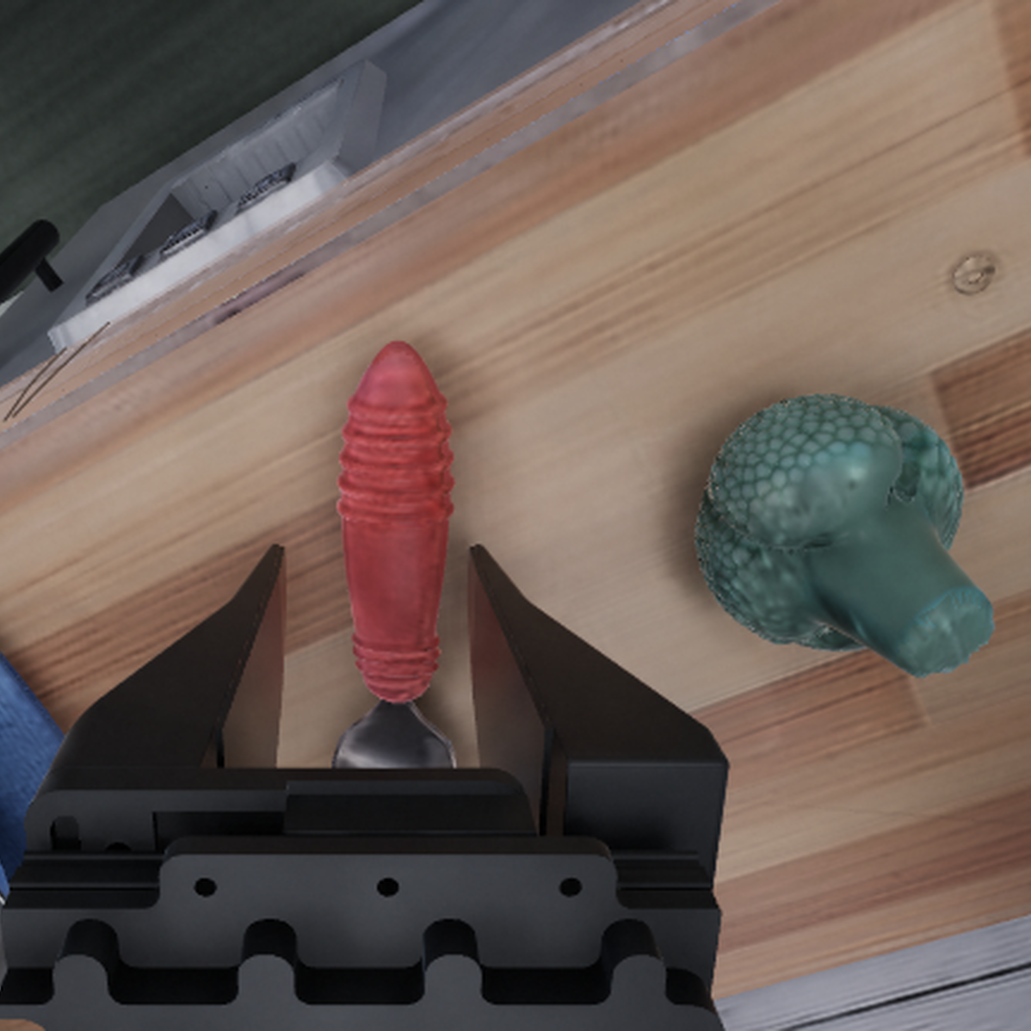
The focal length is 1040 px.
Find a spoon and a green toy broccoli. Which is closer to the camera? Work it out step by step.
Spoon: pixel (404, 602), depth ≈ 20.9 cm
Green toy broccoli: pixel (831, 483), depth ≈ 16.8 cm
Depths: 16.8 < 20.9
Answer: green toy broccoli
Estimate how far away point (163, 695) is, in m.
0.14
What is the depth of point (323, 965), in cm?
11.7
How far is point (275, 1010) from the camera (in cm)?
11.2
